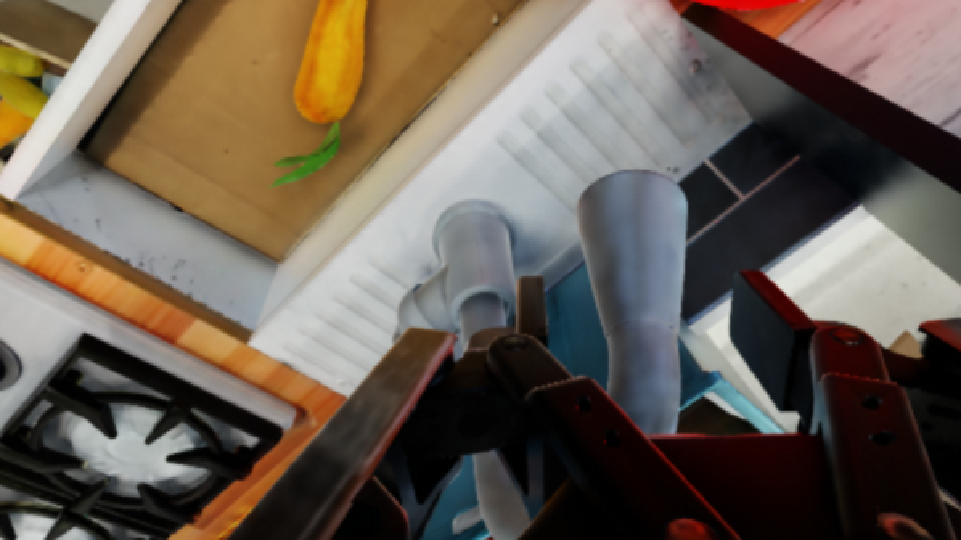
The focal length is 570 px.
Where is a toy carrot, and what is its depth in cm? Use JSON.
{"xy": [323, 92], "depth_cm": 34.4}
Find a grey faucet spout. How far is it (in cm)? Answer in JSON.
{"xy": [646, 232], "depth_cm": 17.3}
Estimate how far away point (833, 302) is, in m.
1.22
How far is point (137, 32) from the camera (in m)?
0.29
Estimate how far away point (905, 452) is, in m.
0.08
